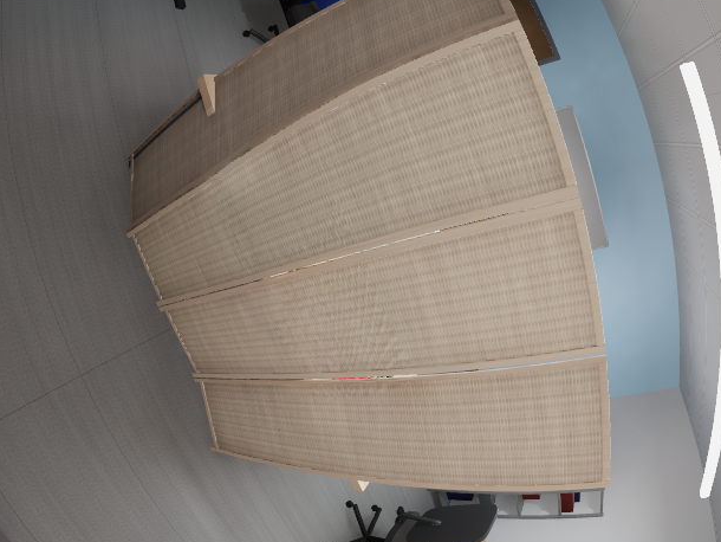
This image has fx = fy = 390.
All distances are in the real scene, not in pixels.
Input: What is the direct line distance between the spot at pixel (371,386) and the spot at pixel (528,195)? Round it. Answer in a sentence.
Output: Measured point to point, the spot at pixel (371,386) and the spot at pixel (528,195) are 78 centimeters apart.
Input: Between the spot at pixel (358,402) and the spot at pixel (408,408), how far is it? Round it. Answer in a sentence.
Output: The distance from the spot at pixel (408,408) to the spot at pixel (358,402) is 19 centimeters.
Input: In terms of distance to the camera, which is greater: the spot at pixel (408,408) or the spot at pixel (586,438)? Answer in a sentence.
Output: Given the spot at pixel (408,408) and the spot at pixel (586,438), the farther one from the lens is the spot at pixel (408,408).
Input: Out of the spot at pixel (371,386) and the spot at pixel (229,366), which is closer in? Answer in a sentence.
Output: Of the spot at pixel (229,366) and the spot at pixel (371,386), the one nearer the lens is the spot at pixel (371,386).
